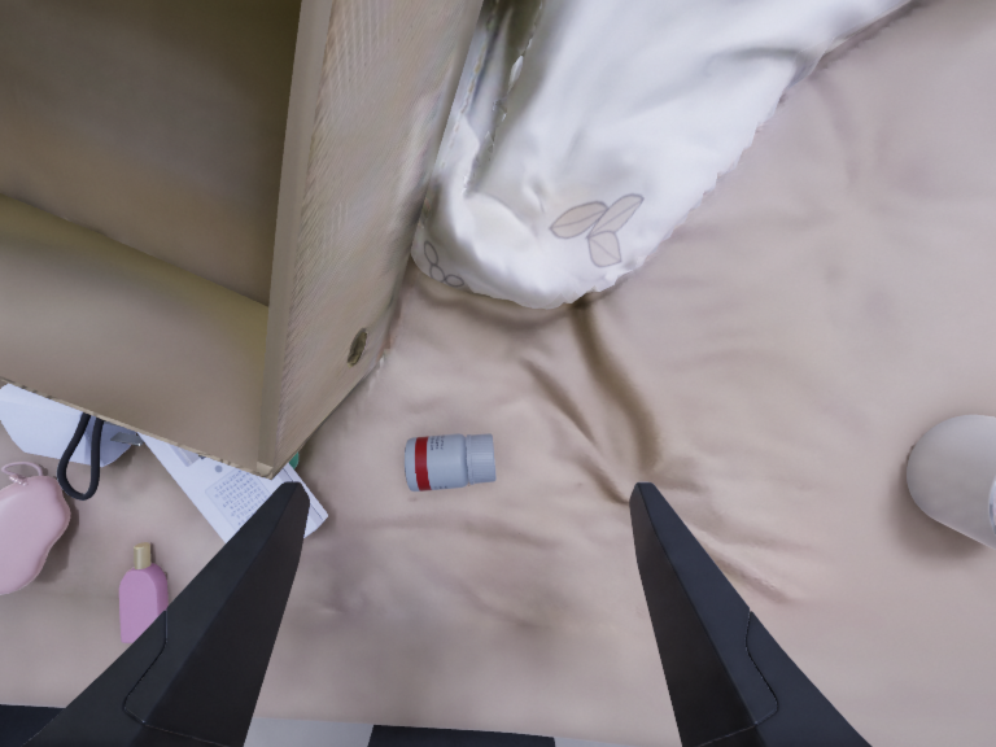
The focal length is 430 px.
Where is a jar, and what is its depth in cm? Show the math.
Location: (962, 483)
Edge pixels: (951, 417), (951, 527)
Size in pixels = 527 - 417 = 110 px
Physical size ≈ 6.0 cm
Distance from the camera = focal length * physical size / size in pixels = 430 * 6.0 / 110 = 23.5 cm
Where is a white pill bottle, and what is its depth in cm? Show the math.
Location: (435, 464)
Edge pixels: (404, 465), (466, 459)
Size in pixels = sqrt((466 - 404)^2 + (465 - 459)^2) = 62 px
Physical size ≈ 3.3 cm
Distance from the camera = focal length * physical size / size in pixels = 430 * 3.3 / 62 = 22.9 cm
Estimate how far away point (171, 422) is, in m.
0.164
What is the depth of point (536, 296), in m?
0.199
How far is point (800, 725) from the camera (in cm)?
6.8
